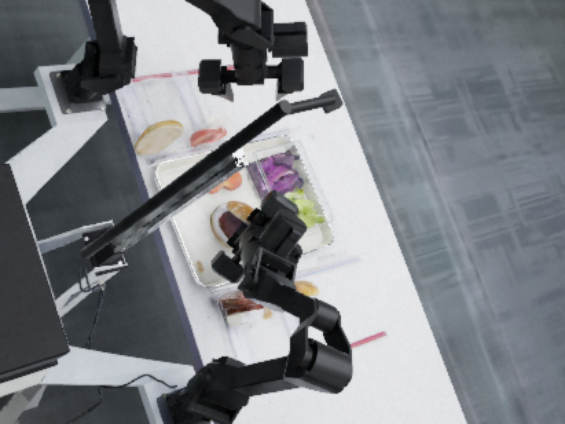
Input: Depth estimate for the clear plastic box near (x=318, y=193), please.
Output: Around 1.82 m.
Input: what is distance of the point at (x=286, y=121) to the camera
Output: About 1.90 m from the camera.
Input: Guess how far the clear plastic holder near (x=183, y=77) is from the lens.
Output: Roughly 1.76 m.
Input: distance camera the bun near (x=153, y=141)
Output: Somewhere near 1.61 m.
